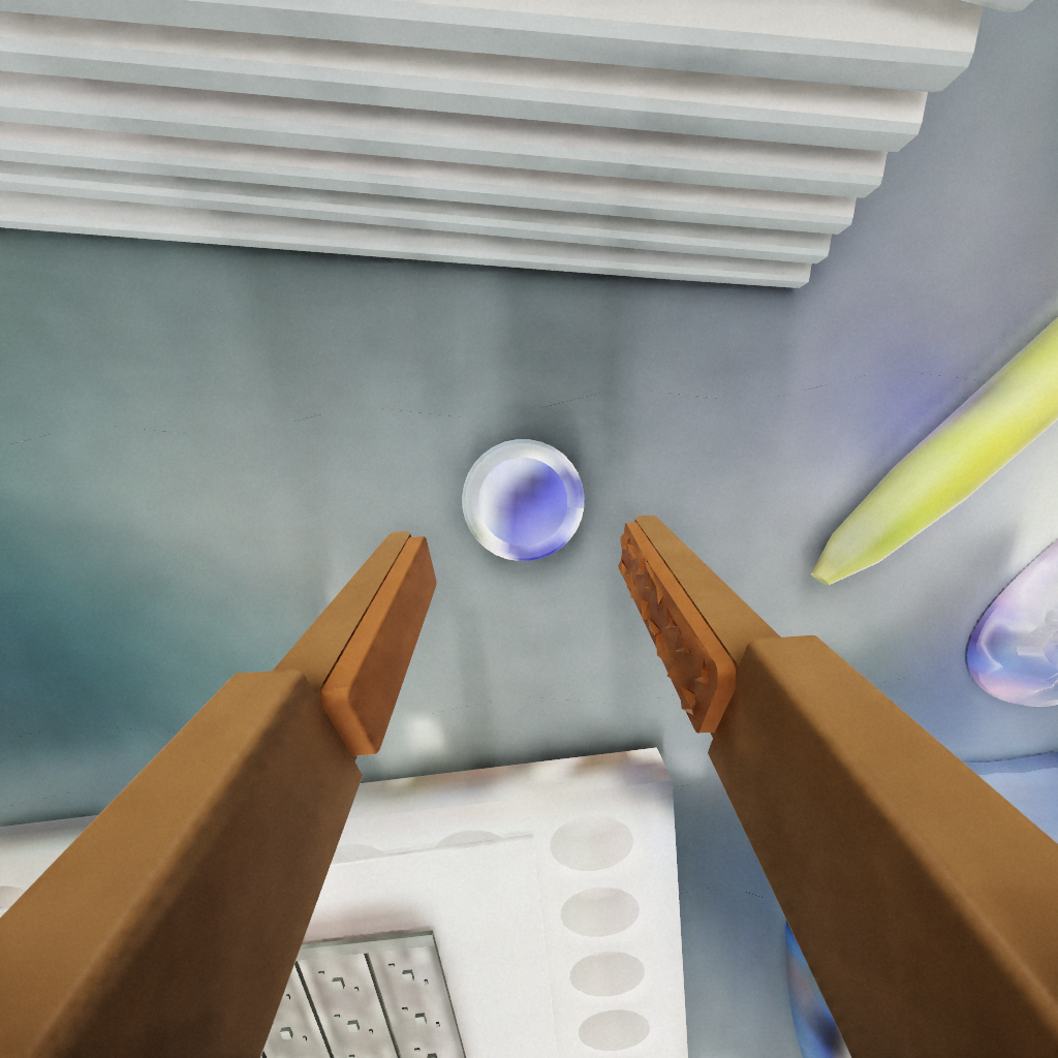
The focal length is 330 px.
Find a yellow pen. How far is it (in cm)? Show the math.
Location: (932, 481)
Endpoints: (926, 437), (975, 490)
Size in pixels = √((975 - 926)² + (490 - 437)²) = 72 px
Physical size ≈ 1.8 cm
Distance from the camera = focal length · physical size / size in pixels = 330 · 1.8 / 72 = 8.2 cm
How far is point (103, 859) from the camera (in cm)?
2.1
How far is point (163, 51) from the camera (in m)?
0.049
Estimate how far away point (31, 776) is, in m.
0.113
